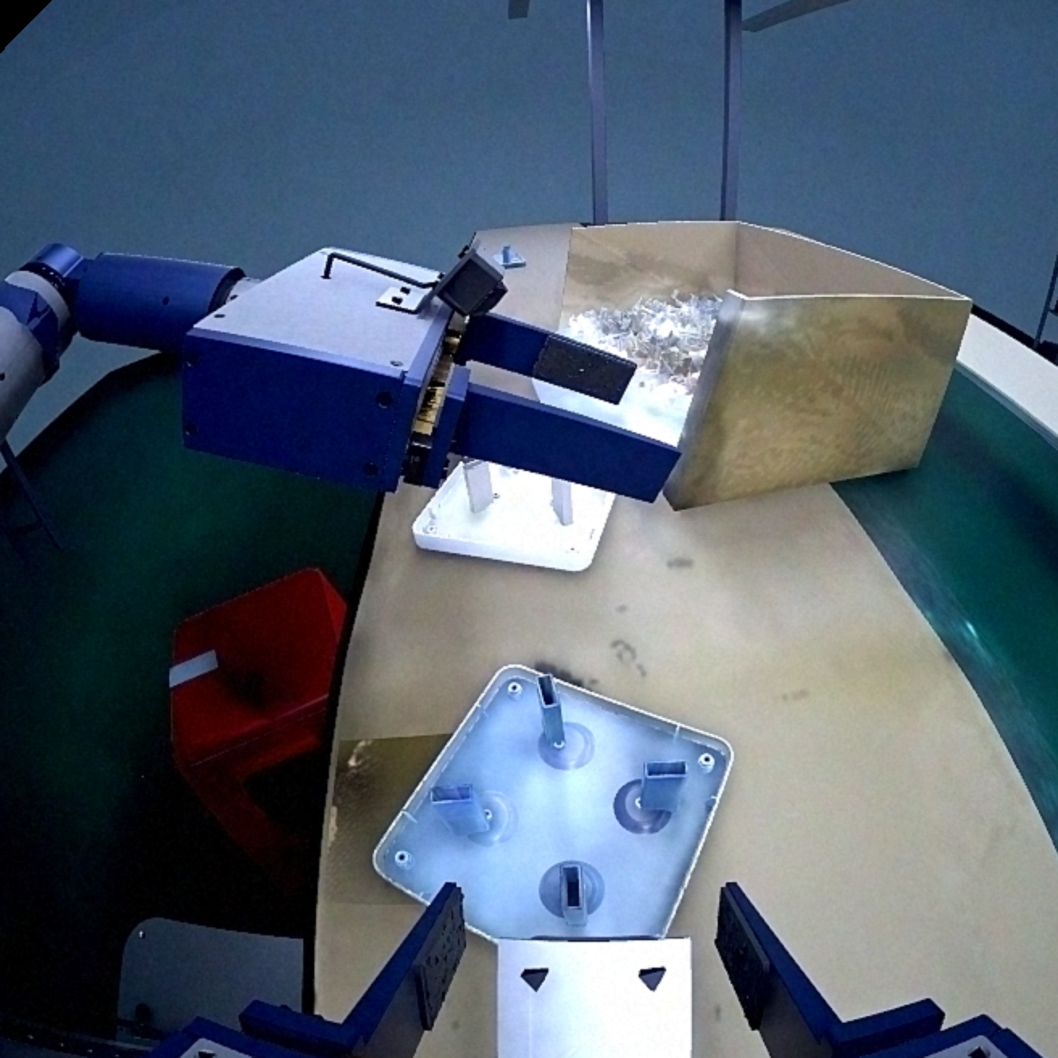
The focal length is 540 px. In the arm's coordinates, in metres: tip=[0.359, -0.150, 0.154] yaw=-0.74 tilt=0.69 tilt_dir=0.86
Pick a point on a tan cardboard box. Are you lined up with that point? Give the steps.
Tan cardboard box: pixel (841, 355)
Going straight down, the gripper lands at: (594, 946)
Gap right in the picture ~ 0.189 m
Gap up in the picture ~ 0.338 m
Picture right, in the arm's axes = (cos(yaw), sin(yaw)) = (cos(-0.74), sin(-0.74)) = (0.738, -0.674)
Picture up, in the arm's axes = (-sin(yaw), cos(yaw)) = (0.674, 0.738)
Move = gap right * picture right + gap up * picture up = 0.189 * (0.738, -0.674) + 0.338 * (0.674, 0.738) = (0.367, 0.122) m
Target = tip + move = (0.359, -0.150) + (0.367, 0.122) = (0.726, -0.028) m
Length of the move = sqrt(0.367**2 + 0.122**2) = 0.387 m
Lined up (within 0.02 m)? 0.387 >= 0.02, so no
